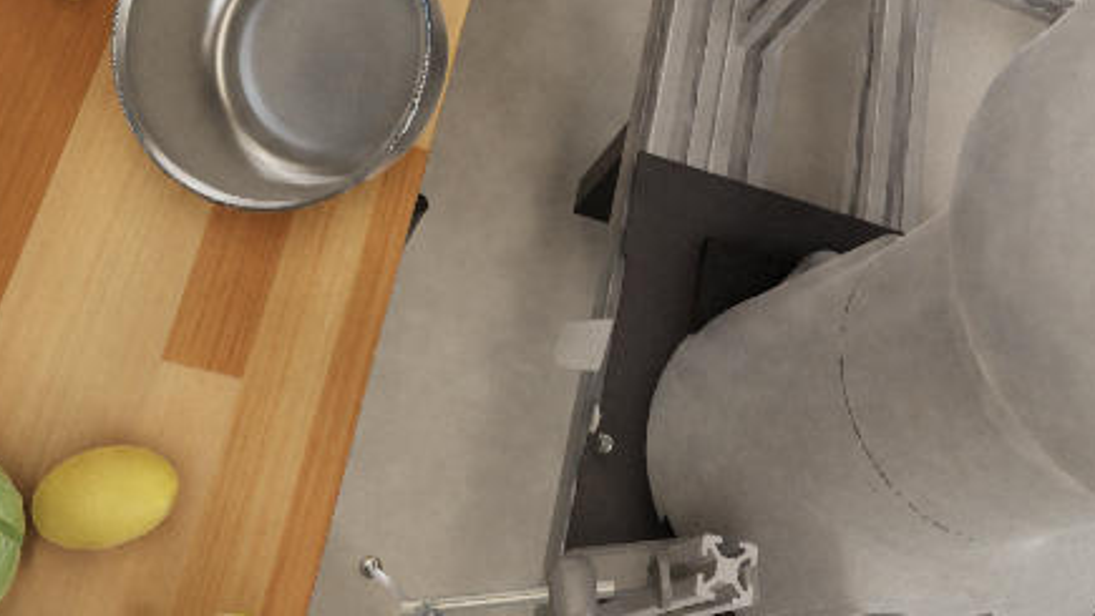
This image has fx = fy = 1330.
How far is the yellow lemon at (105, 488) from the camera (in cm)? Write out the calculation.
True span ≈ 3.4 cm
Edges: (105, 448), (105, 548)
Span in pixels = 548 - 448 = 100 px
Depth = focal length · true span / span in pixels = 1330 · 3.4 / 100 = 45.2 cm
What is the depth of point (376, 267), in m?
0.552
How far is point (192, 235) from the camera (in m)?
0.527
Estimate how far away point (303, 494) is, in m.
0.507
